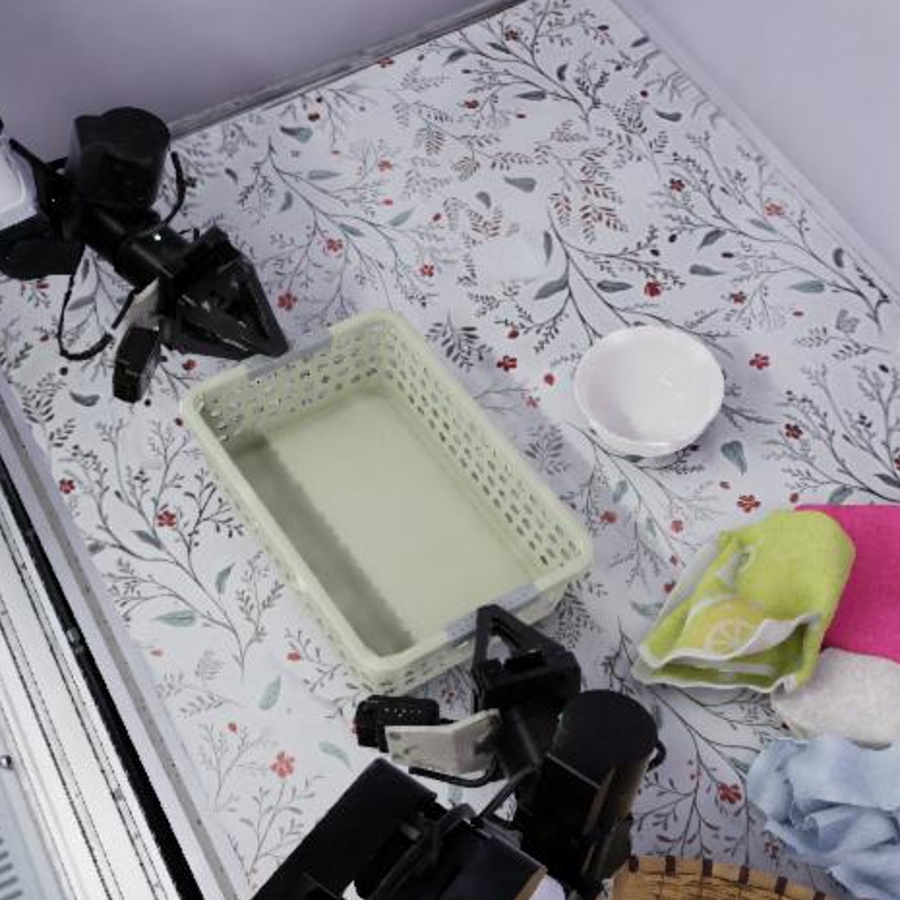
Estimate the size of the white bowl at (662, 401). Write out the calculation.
Real size ≈ 11.6 cm
Edge pixels: (600, 339), (698, 437)
Size in pixels = √((698 - 600)² + (437 - 339)²) = 139 px
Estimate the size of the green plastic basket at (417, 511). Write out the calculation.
Real size ≈ 25.4 cm
Edge pixels: (288, 346), (475, 614)
Size in pixels = √((475 - 288)² + (614 - 346)²) = 327 px
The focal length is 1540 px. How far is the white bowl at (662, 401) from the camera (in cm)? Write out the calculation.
Distance = focal length × real size / size in pixels = 1540 × 11.6 / 139 = 128.5 cm
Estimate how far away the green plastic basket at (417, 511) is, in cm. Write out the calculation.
Distance = focal length × real size / size in pixels = 1540 × 25.4 / 327 = 119.6 cm
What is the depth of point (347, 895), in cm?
106.5
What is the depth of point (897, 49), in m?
1.212
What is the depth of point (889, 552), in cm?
115.1
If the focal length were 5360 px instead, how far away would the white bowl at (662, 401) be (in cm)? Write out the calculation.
Distance = focal length × real size / size in pixels = 5360 × 11.6 / 139 = 447.3 cm
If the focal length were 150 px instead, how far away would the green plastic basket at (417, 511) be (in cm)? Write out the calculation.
Distance = focal length × real size / size in pixels = 150 × 25.4 / 327 = 11.7 cm
